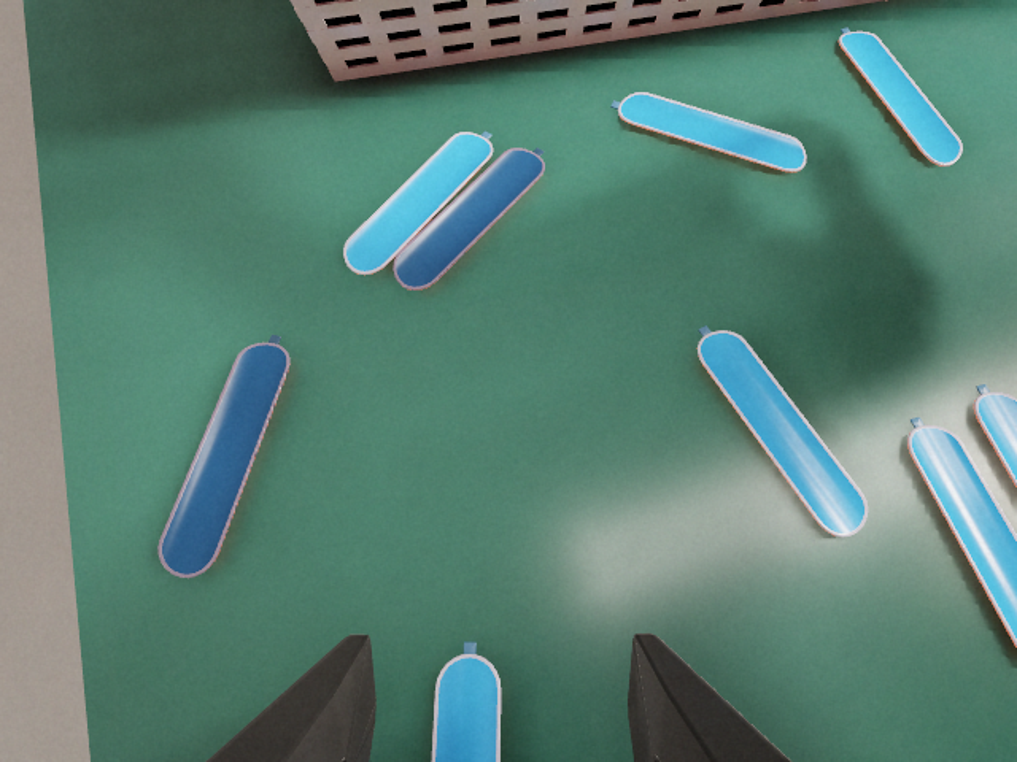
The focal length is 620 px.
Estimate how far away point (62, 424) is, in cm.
15.9
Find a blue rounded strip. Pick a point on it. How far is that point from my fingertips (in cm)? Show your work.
Where the fingertips would meet: at (501, 670), depth ≈ 8.7 cm
Blue rounded strip: at (477, 727), depth ≈ 13.5 cm
Forward = object depth − fingertip depth = 13.5 − 8.7 = 4.8 cm
Right of the fingertips ≈ -0.6 cm
Down from the fingertips ≈ 3.5 cm
Total distance = √(forward² + right² + down²) = √(4.8² + (-0.6)² + 3.5²) = 6.0 cm
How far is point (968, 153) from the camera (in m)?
0.202
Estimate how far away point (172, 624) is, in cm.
14.2
